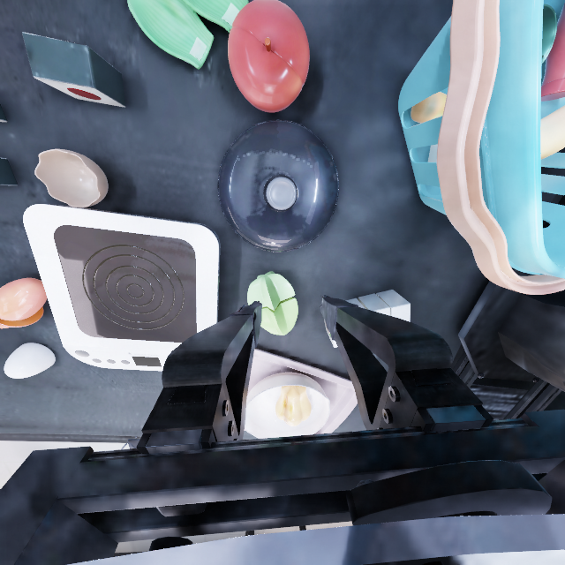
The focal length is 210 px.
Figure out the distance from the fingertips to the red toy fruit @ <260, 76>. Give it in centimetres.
around 15.0 centimetres
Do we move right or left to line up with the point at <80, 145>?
left
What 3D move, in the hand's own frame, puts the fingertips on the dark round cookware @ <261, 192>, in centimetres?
left by 2.0 centimetres, up by 6.0 centimetres and forward by 8.6 centimetres
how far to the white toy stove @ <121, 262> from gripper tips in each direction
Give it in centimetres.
left by 14.7 centimetres, up by 0.6 centimetres and forward by 5.9 centimetres
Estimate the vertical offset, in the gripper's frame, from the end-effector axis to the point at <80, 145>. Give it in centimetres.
up by 9.7 centimetres
